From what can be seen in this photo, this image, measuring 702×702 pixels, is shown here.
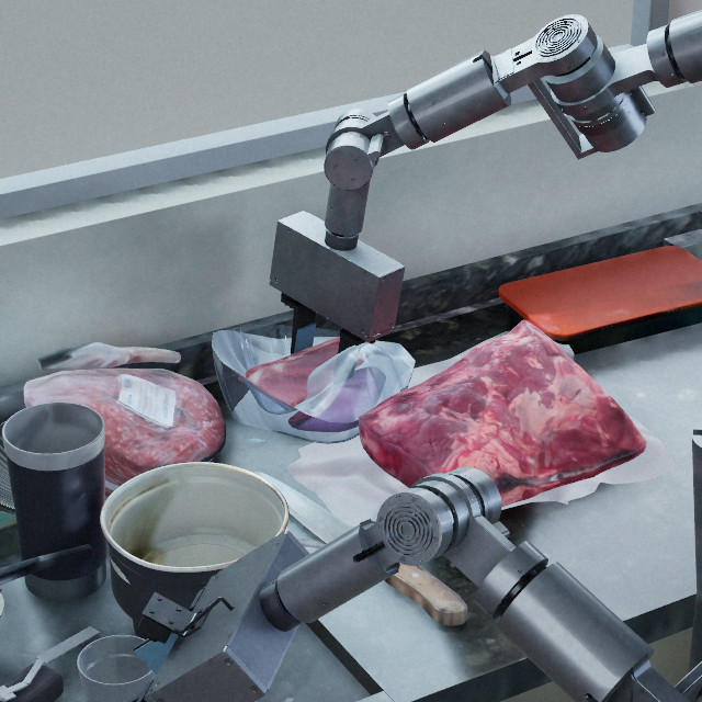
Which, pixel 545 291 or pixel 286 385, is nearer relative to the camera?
pixel 286 385

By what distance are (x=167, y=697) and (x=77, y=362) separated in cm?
76.9

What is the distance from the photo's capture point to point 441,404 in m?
2.110

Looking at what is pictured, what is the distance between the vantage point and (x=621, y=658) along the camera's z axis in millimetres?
1325

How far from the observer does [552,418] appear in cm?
212.3

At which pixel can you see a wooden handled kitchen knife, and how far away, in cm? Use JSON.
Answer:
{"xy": [438, 593], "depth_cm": 191.6}

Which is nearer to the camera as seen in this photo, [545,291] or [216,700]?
[216,700]

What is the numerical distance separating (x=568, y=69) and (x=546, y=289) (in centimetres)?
47.5

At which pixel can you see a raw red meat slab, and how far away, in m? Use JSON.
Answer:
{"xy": [538, 391], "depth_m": 2.149}

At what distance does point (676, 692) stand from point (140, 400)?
35.69 inches

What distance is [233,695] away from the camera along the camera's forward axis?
4.535 feet

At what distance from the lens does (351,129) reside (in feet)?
6.808

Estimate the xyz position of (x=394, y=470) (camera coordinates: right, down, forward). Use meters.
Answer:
(0.045, 0.125, 2.102)

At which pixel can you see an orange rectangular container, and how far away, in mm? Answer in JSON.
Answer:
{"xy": [684, 319], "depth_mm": 2405}

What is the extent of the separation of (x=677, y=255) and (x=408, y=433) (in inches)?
22.78

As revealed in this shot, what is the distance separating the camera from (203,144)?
228.8cm

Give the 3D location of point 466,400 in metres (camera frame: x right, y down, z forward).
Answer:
(0.122, 0.053, 2.116)

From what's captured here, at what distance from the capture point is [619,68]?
2.016 m

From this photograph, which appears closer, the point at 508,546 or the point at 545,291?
the point at 508,546

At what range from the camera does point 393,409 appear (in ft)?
6.992
